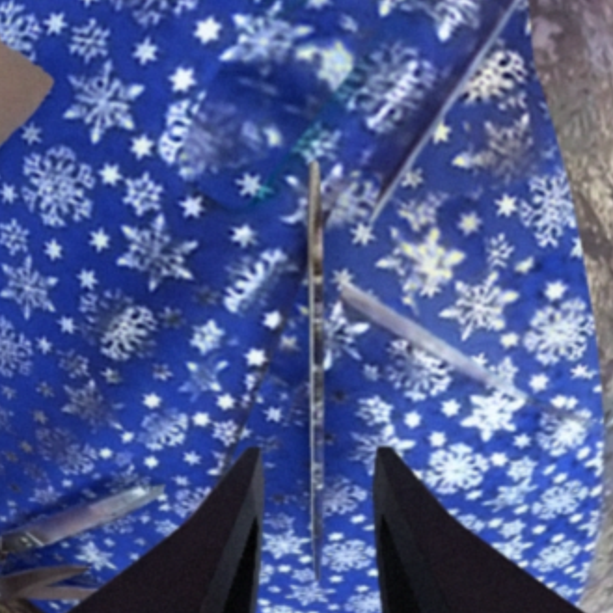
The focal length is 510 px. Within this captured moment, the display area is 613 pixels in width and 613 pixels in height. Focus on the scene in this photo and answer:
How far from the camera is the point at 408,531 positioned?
71mm

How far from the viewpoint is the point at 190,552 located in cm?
6.3

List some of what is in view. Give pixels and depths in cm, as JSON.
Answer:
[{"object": "blue handled scissors", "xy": [40, 584], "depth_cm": 21.8}, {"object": "thin metal rod", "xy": [317, 351], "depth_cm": 16.1}]

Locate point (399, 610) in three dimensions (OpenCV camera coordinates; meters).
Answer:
(0.018, 0.058, 0.084)

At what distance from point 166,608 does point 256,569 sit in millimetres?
46

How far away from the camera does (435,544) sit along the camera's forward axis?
6.4cm

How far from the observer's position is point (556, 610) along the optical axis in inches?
1.83

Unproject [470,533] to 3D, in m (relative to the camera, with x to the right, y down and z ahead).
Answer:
(0.024, 0.033, 0.066)

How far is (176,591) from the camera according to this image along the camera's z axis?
0.054 meters

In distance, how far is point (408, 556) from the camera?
70 millimetres

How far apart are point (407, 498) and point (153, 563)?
0.042 metres

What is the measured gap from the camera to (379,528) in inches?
3.82

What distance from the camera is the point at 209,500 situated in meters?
0.079

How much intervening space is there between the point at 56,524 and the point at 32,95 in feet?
0.617
